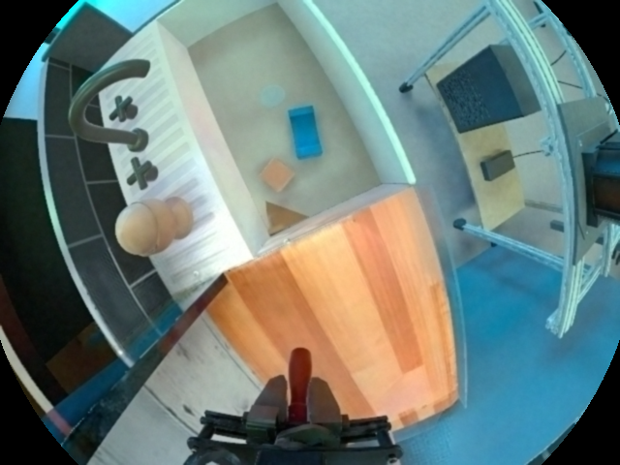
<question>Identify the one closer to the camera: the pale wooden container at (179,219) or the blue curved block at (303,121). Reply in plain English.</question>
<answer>Closer: the pale wooden container</answer>
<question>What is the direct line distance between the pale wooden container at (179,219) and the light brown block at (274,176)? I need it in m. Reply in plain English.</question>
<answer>Just about 0.115 meters.</answer>
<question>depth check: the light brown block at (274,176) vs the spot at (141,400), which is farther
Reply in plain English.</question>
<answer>The light brown block at (274,176), I'd say.</answer>
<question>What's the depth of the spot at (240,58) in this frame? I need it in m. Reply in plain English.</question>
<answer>About 0.243 meters.</answer>
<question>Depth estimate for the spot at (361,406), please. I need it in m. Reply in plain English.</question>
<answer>About 0.254 meters from the camera.</answer>
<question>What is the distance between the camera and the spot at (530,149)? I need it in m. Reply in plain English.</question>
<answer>That's 0.648 meters.</answer>
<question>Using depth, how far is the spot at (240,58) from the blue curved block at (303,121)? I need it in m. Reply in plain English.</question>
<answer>Estimated: 0.145 meters.</answer>
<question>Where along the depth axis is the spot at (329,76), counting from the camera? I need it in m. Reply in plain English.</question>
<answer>Somewhere near 0.240 meters.</answer>
